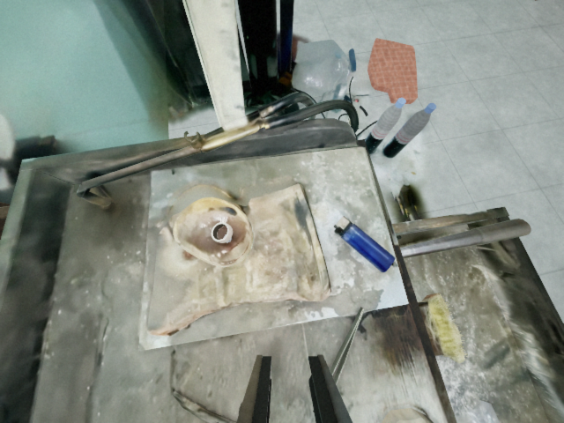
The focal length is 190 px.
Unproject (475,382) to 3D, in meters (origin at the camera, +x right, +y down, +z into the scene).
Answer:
(0.303, 0.268, 0.295)

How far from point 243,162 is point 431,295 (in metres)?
0.38

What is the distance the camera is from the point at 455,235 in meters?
0.30

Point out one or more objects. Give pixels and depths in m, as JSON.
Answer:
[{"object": "scissors", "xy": [209, 415], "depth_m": 0.195}, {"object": "gas torch", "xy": [215, 143], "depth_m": 0.225}, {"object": "shallow round bowl", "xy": [194, 218], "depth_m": 0.216}, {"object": "metal tweezers", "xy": [349, 341], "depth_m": 0.211}, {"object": "reddish-orange mat", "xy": [385, 68], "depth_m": 1.240}]

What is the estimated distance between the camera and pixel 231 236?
0.693 feet

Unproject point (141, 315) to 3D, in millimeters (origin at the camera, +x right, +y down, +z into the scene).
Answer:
(-163, 120, 219)

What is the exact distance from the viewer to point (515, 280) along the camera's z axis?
0.30 m

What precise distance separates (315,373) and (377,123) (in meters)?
1.04

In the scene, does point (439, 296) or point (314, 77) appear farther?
point (314, 77)

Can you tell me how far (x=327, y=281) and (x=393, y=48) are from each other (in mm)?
1771

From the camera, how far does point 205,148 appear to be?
0.739 feet

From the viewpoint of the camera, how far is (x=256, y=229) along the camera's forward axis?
0.22m

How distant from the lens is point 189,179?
0.885 feet

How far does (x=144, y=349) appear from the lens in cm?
20.9

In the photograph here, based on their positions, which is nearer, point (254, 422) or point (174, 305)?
point (254, 422)

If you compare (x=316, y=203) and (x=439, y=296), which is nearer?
(x=316, y=203)

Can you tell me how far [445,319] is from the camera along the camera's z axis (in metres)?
0.31

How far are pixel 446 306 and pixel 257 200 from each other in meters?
0.37
